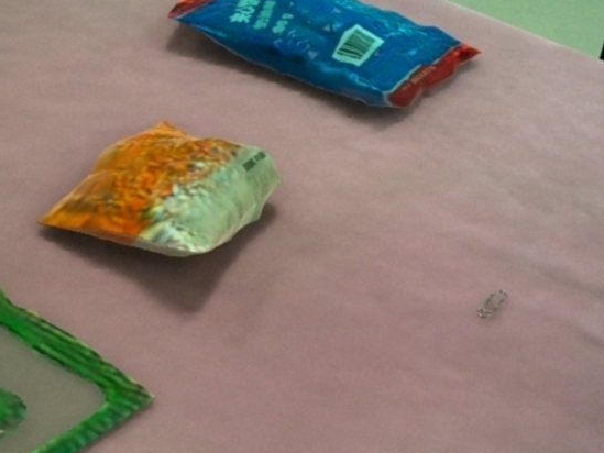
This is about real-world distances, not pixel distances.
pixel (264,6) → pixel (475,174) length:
7.5 in
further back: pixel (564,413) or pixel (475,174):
pixel (475,174)
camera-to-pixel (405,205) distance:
32.5 in
